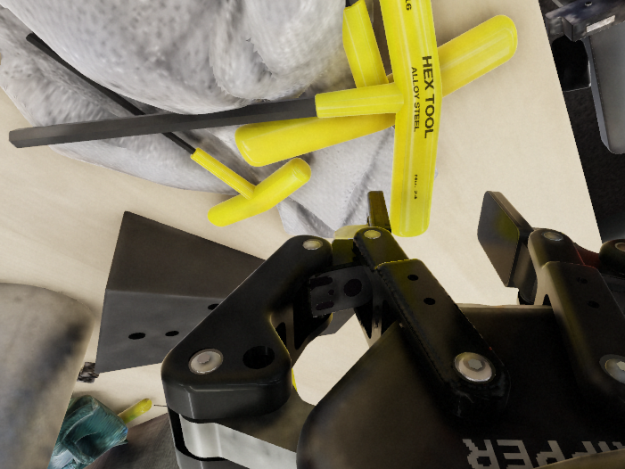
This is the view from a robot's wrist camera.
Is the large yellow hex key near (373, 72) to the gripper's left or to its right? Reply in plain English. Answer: I'd say left.
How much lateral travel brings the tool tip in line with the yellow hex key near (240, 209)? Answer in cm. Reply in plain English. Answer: I'd say 10 centimetres to the left.
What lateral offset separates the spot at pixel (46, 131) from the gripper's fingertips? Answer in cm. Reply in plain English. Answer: Just about 16 centimetres to the left.
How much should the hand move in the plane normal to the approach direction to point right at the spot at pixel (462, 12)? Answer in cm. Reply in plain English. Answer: Aligning the claw with the spot at pixel (462, 12) in the gripper's own frame takes 2 centimetres to the right and 8 centimetres up.
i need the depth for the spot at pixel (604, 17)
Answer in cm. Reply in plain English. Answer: Around 27 centimetres.
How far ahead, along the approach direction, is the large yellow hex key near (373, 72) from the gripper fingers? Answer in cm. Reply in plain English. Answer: Something like 2 centimetres.
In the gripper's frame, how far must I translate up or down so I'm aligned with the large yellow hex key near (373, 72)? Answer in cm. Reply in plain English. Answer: The up/down offset of the large yellow hex key near (373, 72) from the tool axis, in the tool frame, is 5 centimetres up.
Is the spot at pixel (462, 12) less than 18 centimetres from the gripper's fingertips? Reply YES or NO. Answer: YES.
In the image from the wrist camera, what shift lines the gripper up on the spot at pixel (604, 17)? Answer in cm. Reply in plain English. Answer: Move 13 centimetres to the right and 8 centimetres up.
